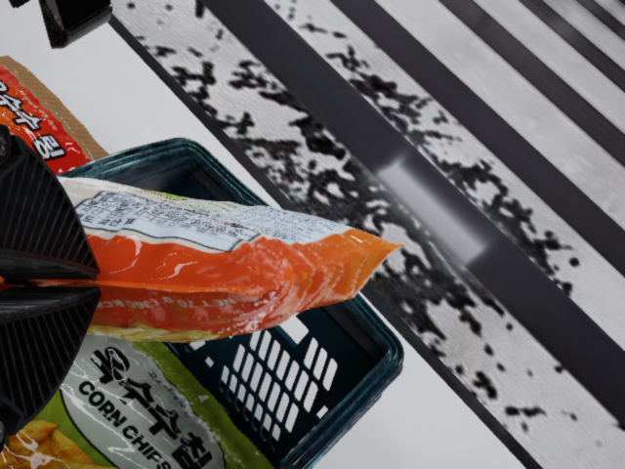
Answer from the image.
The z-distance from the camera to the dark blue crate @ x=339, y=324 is 46.0 cm.
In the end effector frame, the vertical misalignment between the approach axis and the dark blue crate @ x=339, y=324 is 3.0 cm down.
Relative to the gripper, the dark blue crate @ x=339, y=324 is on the right.
